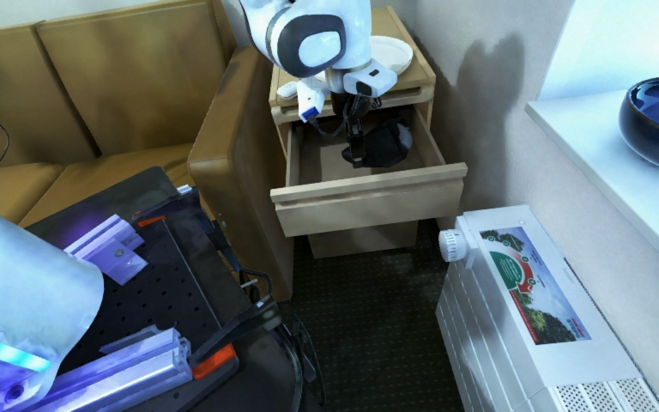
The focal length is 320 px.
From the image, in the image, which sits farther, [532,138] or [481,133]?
[481,133]

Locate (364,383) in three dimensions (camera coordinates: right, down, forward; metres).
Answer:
(0.106, 0.543, 0.976)

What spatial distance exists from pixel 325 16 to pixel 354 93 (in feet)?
0.44

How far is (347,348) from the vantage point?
1.05 m

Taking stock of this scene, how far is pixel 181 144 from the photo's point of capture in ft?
3.92

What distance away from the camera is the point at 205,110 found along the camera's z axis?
1.14 m

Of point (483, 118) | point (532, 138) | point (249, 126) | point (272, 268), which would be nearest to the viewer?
point (532, 138)

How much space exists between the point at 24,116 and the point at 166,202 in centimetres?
112.0

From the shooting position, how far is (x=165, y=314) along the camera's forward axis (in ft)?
1.25

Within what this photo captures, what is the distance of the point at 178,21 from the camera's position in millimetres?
1010

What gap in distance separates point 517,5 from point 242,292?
2.171ft

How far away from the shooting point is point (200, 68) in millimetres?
1068

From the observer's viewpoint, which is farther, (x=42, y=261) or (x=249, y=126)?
(x=249, y=126)

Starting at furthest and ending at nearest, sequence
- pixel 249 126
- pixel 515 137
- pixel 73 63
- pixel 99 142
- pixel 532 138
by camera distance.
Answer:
pixel 99 142 > pixel 73 63 > pixel 249 126 > pixel 515 137 > pixel 532 138

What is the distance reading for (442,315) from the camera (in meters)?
0.85

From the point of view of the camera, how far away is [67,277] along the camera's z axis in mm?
308

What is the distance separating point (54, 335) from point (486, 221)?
0.62 m

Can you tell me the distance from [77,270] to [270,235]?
2.012 ft

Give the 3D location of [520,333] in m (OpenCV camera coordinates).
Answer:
(0.270, 0.180, 0.451)

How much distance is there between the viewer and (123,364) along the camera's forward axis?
0.31 m

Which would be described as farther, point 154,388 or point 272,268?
point 272,268

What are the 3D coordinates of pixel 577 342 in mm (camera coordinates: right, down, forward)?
(337, 186, 434)

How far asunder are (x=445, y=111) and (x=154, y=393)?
3.203ft
